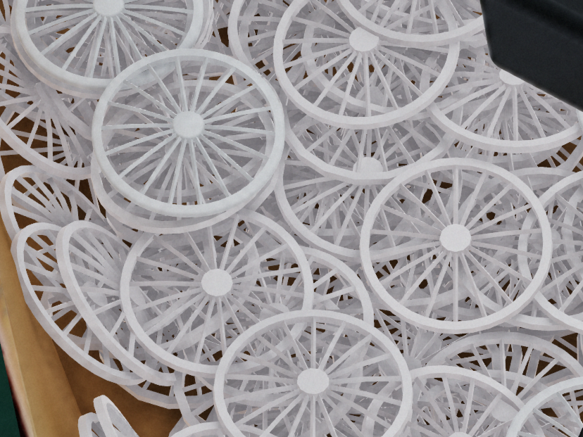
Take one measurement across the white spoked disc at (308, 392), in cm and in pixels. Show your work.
Physical size ~ 5.2 cm
Edge pixels: (213, 392), (412, 392)
Apparent size = 412 - 213 = 199 px
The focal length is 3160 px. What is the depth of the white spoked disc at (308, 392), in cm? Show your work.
Distance = focal length * physical size / apparent size = 3160 * 5.2 / 199 = 82.6 cm
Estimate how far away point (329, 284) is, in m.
0.875
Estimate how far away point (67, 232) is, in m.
0.842
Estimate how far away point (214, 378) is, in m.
0.832
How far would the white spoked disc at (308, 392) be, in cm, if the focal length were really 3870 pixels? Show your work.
Distance = focal length * physical size / apparent size = 3870 * 5.2 / 199 = 101.1 cm
